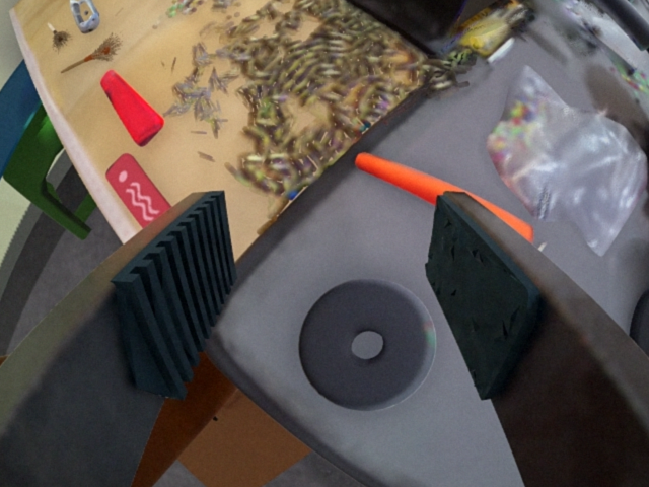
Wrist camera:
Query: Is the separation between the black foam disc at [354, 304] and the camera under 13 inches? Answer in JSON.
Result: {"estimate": true}
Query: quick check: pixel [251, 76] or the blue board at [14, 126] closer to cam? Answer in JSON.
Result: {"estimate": "pixel [251, 76]"}
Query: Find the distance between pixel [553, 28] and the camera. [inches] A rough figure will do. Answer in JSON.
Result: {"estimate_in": 6}
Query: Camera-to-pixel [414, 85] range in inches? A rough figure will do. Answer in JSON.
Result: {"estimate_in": 6}
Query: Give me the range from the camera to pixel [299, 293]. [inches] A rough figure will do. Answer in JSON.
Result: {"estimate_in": 6}
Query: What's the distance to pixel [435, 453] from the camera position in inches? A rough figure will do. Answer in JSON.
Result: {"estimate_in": 5}
